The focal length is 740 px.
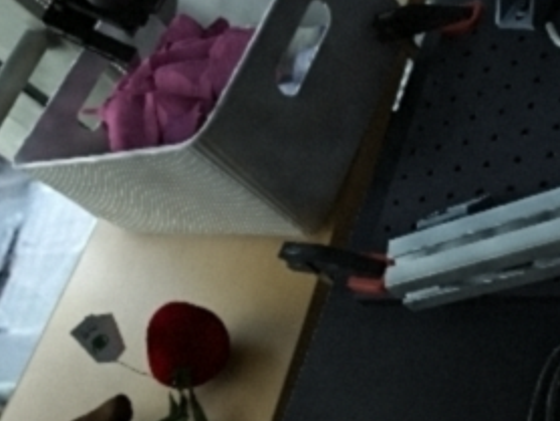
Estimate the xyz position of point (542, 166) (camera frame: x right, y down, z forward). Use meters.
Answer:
(0.187, -0.032, 0.522)

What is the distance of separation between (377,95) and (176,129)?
20.7 cm

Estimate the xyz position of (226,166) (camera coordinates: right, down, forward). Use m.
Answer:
(-0.044, -0.036, 0.623)

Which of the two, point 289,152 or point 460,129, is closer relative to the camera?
point 460,129

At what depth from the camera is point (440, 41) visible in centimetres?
68.5

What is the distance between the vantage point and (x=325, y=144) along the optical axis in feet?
2.260

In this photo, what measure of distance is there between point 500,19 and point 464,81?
0.062 m

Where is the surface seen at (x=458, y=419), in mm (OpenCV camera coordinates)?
(115, 135, 468)

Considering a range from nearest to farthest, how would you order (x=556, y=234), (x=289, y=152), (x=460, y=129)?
(x=556, y=234) → (x=460, y=129) → (x=289, y=152)

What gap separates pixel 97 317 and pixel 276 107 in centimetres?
24.5

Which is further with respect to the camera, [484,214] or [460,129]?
[460,129]

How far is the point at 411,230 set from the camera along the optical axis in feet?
1.880

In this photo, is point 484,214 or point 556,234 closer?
point 556,234

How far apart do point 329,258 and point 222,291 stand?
0.196 meters

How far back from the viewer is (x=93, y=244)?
39.17 inches

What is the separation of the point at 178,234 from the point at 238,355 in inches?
9.14

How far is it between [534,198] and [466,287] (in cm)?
7.5

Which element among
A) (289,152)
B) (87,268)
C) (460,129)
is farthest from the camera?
(87,268)

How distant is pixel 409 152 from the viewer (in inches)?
24.66

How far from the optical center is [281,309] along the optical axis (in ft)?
2.186

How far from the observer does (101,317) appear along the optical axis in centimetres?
67.4

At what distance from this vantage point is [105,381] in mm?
792

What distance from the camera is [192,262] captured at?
2.653 feet
